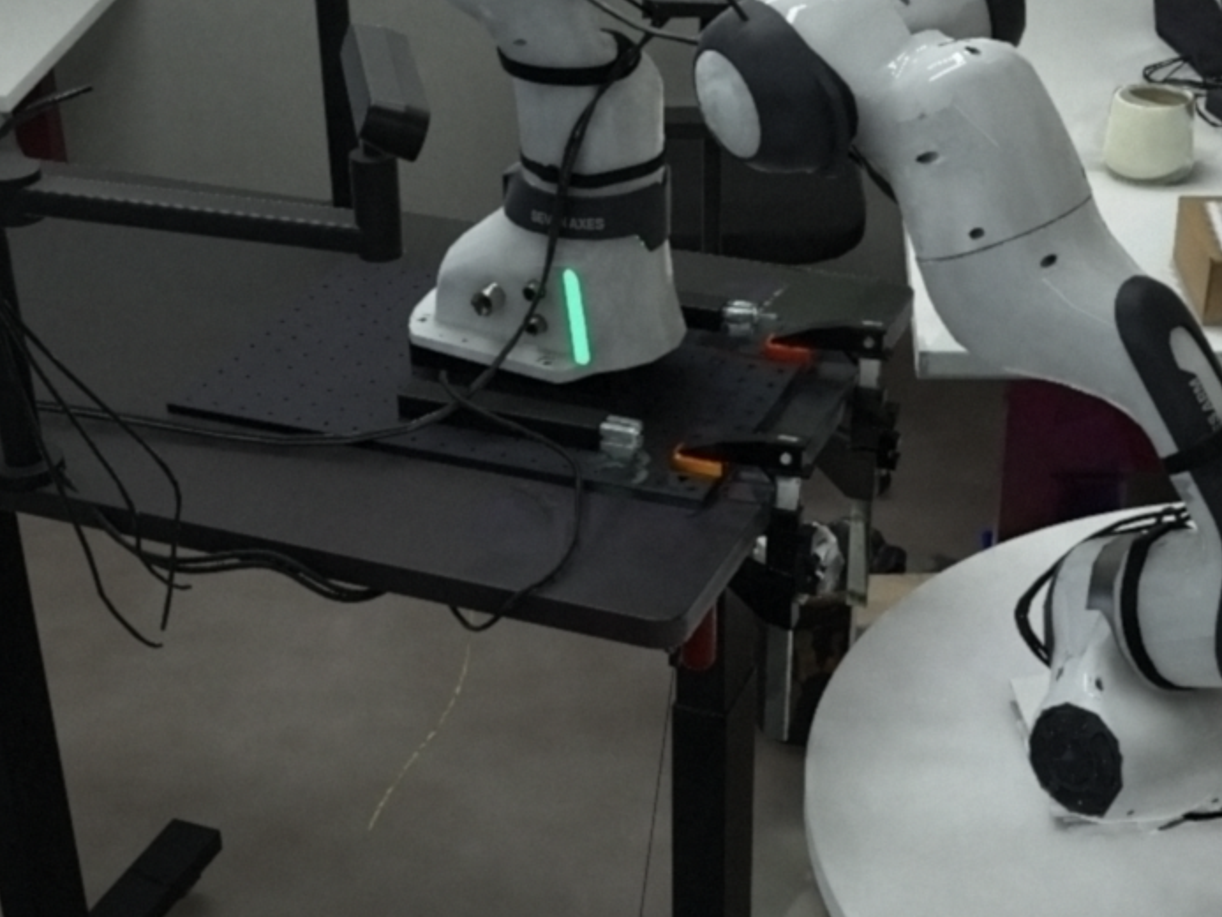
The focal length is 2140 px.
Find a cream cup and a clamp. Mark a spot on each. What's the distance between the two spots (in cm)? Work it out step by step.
Cream cup: pixel (1161, 126), depth ≈ 262.3 cm
Clamp: pixel (783, 570), depth ≈ 161.9 cm
Difference across the image ≈ 76.8 cm
Depth difference = 262.3 - 161.9 = 100.4 cm
Distance = sqrt(difference across the image^2 + depth difference^2) = sqrt(76.8^2 + 100.4^2) = 126.4 cm
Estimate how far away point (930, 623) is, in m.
1.833
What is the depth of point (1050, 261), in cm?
123.0
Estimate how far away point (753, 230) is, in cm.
327.9
